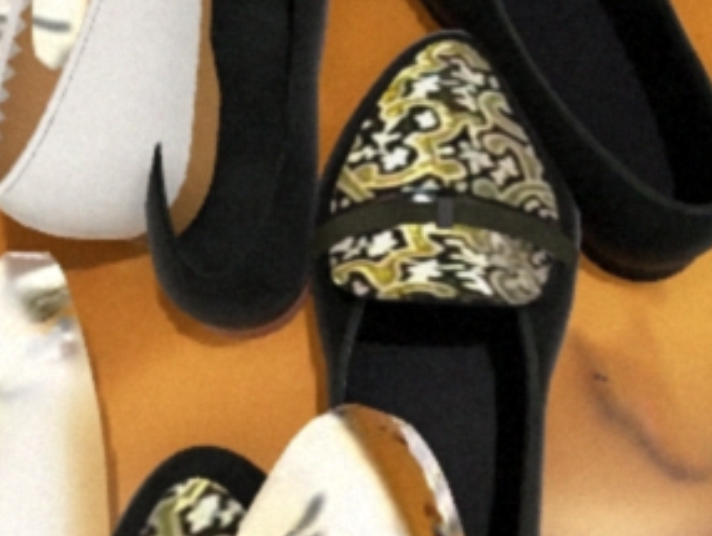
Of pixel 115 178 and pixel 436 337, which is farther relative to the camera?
pixel 436 337

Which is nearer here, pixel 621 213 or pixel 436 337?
pixel 621 213

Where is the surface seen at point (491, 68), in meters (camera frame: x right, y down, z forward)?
(0.047, -0.070, 0.338)

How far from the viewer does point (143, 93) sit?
31.4cm

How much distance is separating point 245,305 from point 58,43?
5.34 inches

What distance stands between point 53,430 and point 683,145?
0.23 meters

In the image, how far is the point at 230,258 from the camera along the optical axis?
0.34 m

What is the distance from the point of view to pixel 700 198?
1.107ft

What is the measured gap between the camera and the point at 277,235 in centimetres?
30.0

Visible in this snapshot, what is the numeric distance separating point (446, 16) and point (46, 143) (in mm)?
154

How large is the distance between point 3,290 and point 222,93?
118 millimetres

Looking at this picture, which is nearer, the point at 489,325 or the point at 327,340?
the point at 327,340

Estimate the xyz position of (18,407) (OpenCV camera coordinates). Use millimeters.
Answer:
(-88, 36, 269)

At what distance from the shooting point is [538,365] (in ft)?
0.95

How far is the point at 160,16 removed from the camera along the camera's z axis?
0.33 meters

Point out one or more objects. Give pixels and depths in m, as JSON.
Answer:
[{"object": "white flat", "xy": [53, 178], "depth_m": 0.298}]

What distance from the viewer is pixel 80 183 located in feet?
0.99

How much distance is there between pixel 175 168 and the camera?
32.5cm
